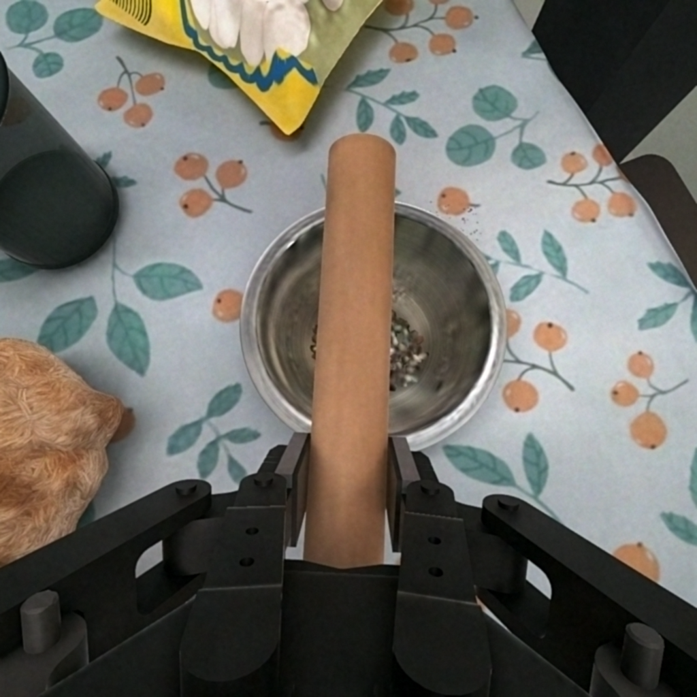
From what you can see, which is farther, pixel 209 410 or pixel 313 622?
pixel 209 410

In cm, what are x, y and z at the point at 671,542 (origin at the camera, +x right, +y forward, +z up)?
(18.7, 24.7, -11.2)

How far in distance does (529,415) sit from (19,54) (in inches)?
17.52

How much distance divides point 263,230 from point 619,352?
0.244 meters

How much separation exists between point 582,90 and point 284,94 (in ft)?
1.234

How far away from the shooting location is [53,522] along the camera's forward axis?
206 mm

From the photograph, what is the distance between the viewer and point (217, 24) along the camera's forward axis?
0.282 metres

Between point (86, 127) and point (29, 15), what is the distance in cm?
11.2

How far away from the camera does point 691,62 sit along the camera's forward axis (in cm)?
44.0

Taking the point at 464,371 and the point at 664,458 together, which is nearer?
the point at 464,371

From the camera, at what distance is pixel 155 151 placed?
0.983 feet

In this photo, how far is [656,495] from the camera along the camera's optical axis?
25.2cm

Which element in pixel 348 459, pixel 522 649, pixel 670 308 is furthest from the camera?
pixel 670 308

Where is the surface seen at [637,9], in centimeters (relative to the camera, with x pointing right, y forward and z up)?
(25.7, 37.8, 30.1)

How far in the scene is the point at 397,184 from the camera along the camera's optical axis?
29.3cm

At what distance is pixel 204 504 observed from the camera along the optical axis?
0.337 ft

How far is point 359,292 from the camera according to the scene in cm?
14.6
